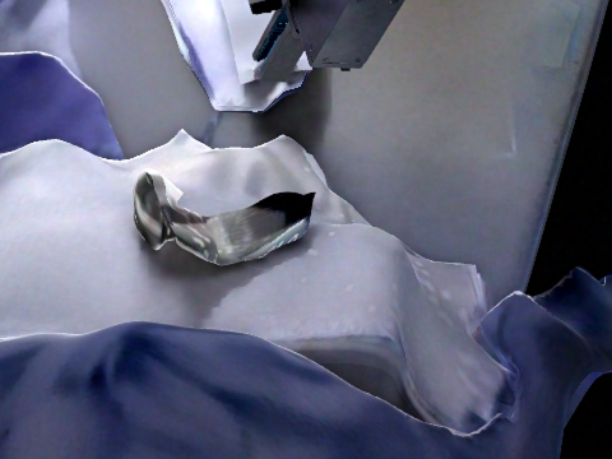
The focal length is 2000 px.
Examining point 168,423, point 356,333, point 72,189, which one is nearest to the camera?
point 168,423

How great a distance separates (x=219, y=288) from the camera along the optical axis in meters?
1.46

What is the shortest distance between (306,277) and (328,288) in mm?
20

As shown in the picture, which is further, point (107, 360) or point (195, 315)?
point (195, 315)

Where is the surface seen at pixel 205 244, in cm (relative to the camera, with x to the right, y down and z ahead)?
(-7.3, 1.1, 145.1)

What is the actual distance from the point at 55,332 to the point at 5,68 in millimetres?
261

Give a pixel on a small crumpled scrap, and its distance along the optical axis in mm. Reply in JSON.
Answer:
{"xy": [253, 242], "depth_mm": 1471}

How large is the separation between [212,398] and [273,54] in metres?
0.34

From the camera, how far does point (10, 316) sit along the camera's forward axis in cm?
146.3

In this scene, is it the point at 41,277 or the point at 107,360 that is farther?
the point at 41,277

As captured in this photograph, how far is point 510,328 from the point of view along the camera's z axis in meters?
1.49

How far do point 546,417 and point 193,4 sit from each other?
454 mm

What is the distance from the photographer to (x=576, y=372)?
4.941ft

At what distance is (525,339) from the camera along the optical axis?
1494mm

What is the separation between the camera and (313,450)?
134.5 cm

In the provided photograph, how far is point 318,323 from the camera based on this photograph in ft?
4.70

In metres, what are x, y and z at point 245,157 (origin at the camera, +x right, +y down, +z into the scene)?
(-0.047, -0.055, 1.539)

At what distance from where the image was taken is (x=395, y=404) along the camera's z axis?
1460 mm
